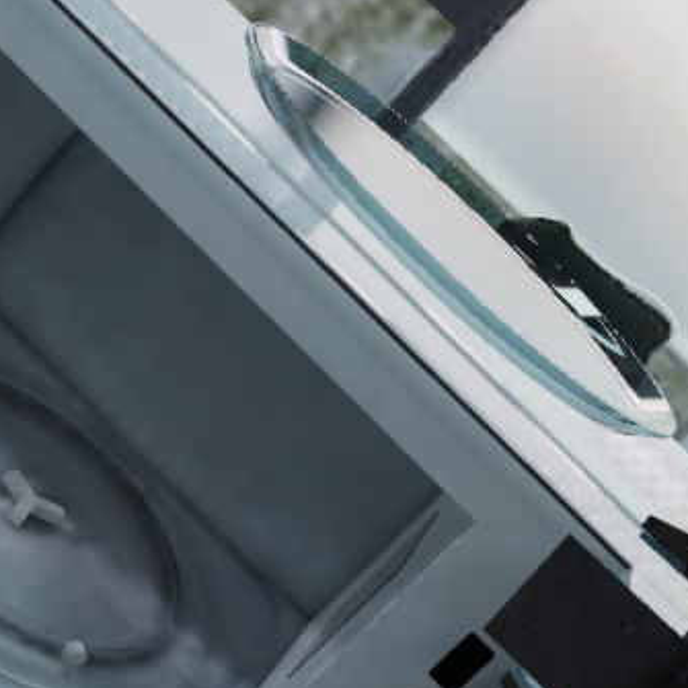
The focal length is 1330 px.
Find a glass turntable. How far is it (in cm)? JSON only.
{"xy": [399, 198], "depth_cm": 55.0}
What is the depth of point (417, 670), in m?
0.458
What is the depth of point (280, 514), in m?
0.739
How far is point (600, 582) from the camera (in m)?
0.275
